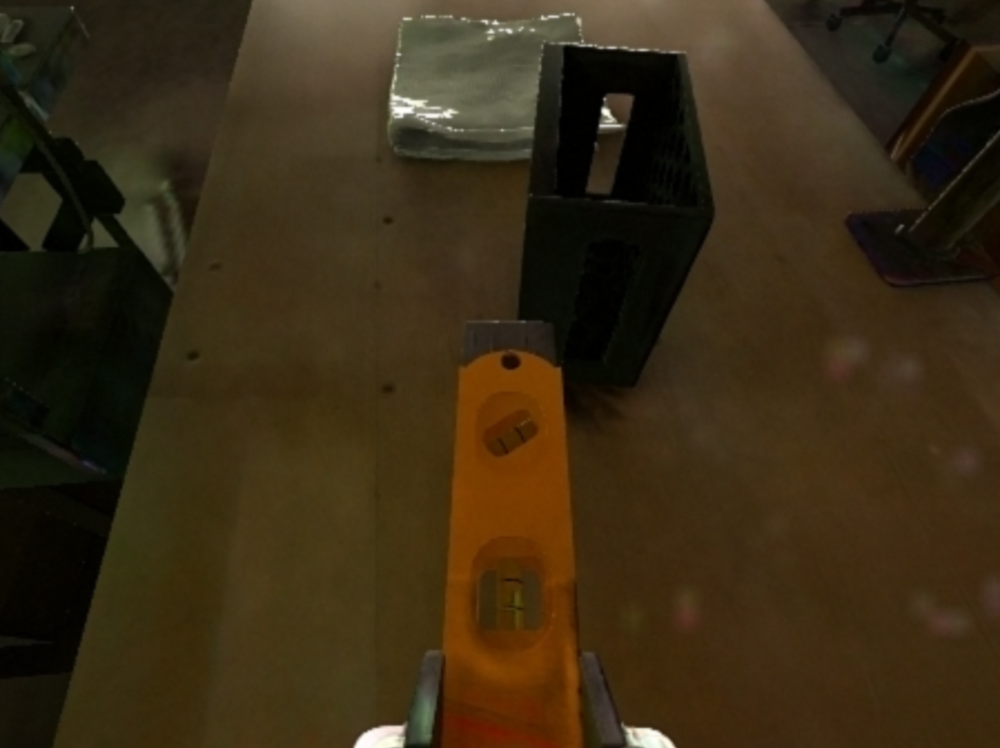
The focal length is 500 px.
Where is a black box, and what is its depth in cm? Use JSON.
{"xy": [667, 228], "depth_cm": 21.3}
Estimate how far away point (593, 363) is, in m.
0.31
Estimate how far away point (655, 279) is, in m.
0.24
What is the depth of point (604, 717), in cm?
12.4
